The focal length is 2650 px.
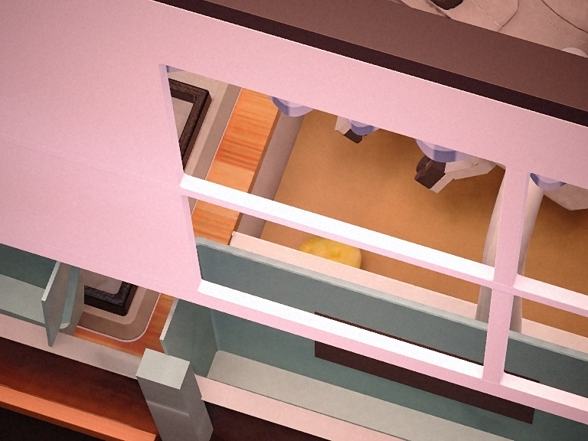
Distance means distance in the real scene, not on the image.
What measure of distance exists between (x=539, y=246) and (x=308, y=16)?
2.114 feet

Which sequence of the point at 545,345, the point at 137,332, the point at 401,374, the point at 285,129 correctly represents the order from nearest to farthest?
the point at 545,345
the point at 401,374
the point at 137,332
the point at 285,129

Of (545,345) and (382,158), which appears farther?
(382,158)

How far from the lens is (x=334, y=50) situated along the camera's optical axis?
0.90m

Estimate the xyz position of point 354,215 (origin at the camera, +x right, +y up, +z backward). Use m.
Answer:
(0.035, 0.003, -1.530)

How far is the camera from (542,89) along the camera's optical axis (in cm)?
88.3

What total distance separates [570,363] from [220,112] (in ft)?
1.00

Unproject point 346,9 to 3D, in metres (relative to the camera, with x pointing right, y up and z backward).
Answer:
(0.018, 0.071, -0.896)

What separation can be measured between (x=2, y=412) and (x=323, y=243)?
0.20m

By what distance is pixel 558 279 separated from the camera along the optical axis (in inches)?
59.54

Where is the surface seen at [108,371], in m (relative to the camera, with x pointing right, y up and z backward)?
(-0.092, -0.075, -1.320)

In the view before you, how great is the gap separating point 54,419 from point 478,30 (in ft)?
1.87

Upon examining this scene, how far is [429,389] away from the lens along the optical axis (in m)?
1.31

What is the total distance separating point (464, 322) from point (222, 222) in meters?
0.24

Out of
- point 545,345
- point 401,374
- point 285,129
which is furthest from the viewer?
point 285,129

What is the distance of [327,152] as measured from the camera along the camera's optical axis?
1.54 metres

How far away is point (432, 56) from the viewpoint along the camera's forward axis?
2.915 feet

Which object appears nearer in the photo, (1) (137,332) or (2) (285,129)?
(1) (137,332)

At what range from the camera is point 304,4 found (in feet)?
2.94

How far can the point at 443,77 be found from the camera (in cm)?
89.2

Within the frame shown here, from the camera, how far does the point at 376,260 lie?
1518 mm

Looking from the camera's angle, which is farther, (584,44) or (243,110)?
(243,110)

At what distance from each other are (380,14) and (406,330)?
38.9 cm
